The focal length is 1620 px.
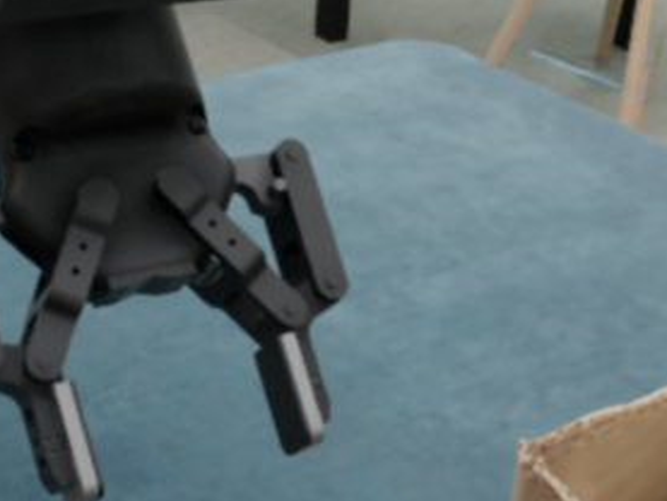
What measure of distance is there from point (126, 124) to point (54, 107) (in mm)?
31

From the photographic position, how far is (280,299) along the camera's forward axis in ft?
1.781

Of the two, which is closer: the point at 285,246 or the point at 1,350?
the point at 1,350

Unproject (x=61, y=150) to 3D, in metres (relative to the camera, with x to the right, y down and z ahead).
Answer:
(-0.089, -0.033, 0.529)

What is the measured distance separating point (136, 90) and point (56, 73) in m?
0.026

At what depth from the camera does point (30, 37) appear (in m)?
0.520

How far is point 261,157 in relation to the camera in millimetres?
567

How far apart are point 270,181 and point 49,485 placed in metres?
0.133

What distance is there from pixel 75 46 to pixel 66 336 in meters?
0.093

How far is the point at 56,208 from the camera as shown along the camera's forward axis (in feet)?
1.713

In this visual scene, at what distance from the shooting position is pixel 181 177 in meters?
0.535

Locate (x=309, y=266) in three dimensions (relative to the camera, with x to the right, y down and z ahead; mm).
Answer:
(-8, 5, 553)

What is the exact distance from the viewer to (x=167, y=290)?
546 millimetres

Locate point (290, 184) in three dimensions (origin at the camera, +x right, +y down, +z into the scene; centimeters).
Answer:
(-1.5, -2.3, 56.0)

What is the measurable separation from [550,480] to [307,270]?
13.1 cm

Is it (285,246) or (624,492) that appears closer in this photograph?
(624,492)

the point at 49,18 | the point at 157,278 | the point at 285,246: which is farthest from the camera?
the point at 285,246

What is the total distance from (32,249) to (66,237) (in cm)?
2.1

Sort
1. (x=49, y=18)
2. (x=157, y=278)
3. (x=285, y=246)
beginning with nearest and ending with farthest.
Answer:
1. (x=49, y=18)
2. (x=157, y=278)
3. (x=285, y=246)

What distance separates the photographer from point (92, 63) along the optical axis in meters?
0.517

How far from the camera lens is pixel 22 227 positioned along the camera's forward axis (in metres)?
0.518

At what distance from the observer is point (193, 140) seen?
1.808 feet
